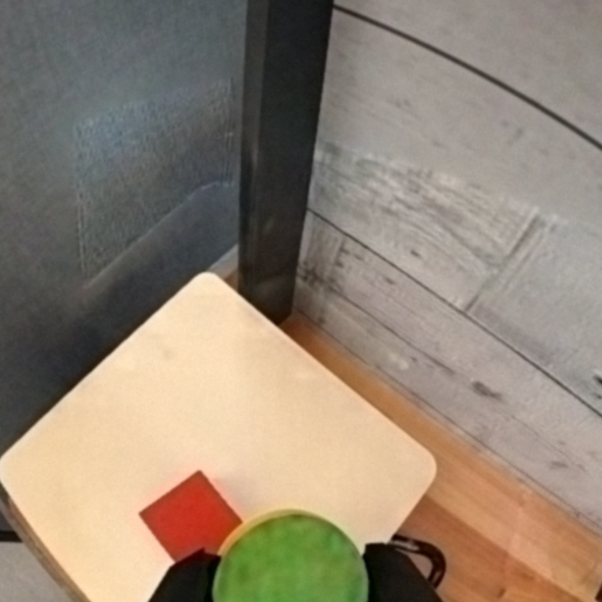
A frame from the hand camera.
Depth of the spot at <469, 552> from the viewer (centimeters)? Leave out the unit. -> 25.5
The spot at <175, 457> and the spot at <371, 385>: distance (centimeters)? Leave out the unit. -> 16.5
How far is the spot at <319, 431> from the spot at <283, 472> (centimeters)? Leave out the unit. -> 2.4
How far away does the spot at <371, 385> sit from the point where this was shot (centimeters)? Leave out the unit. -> 30.9
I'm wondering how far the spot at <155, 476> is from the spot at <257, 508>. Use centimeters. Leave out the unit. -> 4.6
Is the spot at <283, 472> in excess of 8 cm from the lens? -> Yes.
